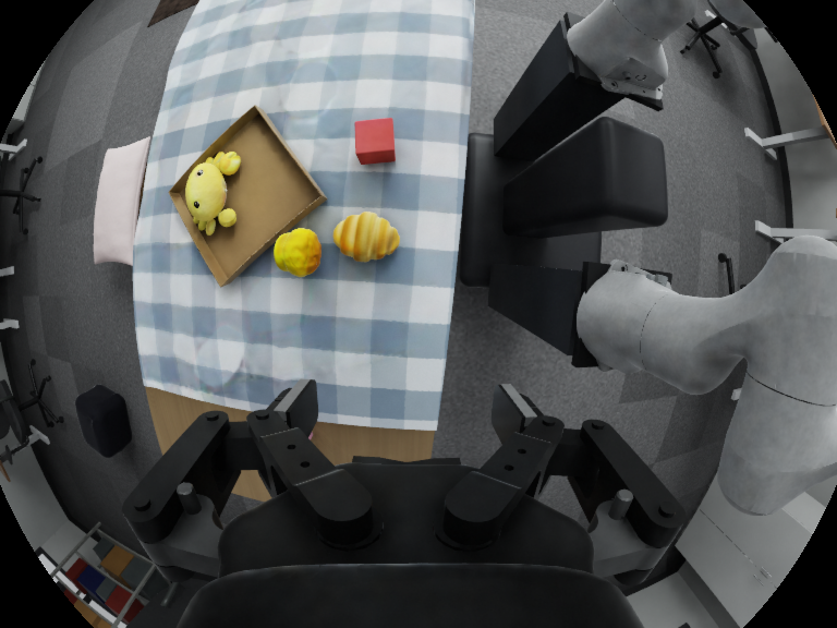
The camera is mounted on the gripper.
Q: How far do I need to slide sideways to line up with the red block in millimetres?
A: left 43 mm
Q: Tell me how much farther the gripper must advance to line up with the yellow crab toy. Give it in millimetres.
A: around 248 mm
Q: Determine the axial distance between the fingertips and the red block. Give it in millimetres.
A: around 248 mm
Q: Teleop here — fingers closer to the spot at pixel 393,89 or the spot at pixel 619,304?
A: the spot at pixel 619,304
Q: lateral/vertical alignment correction for the yellow crab toy
Give it in millimetres.
A: left 285 mm and up 172 mm
Q: Is the spot at pixel 419,454 still farther away than 600 mm along the line the tool tip is pointing? Yes or no?
A: no
